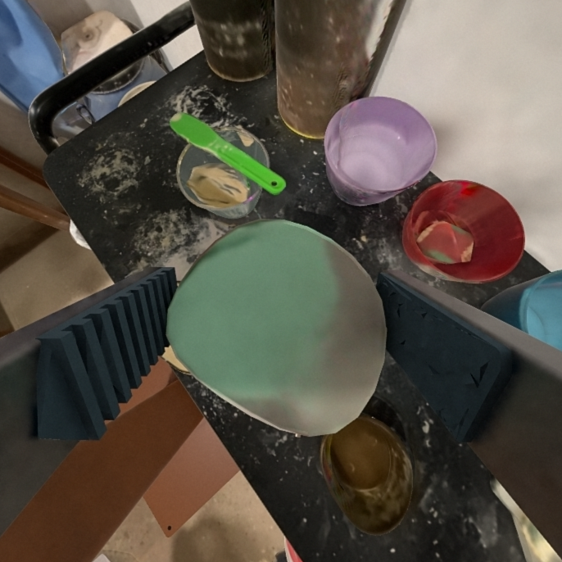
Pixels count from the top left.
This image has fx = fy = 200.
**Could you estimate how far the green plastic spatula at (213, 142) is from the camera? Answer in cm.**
20.8cm

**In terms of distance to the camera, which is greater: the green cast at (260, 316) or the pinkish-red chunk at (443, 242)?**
the pinkish-red chunk

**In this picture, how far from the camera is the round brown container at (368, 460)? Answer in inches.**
8.4in

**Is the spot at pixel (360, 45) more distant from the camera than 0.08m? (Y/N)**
Y

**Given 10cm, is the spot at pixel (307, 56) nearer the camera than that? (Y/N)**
N

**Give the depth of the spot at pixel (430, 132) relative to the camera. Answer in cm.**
20.7cm

